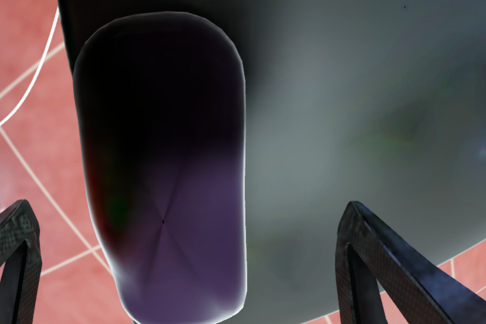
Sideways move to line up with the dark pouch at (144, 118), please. 19 mm to the left
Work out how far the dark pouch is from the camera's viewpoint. 151 mm
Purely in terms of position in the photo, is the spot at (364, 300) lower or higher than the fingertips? lower
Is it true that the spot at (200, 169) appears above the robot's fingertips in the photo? yes
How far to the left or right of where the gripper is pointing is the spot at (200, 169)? 6 mm to the right
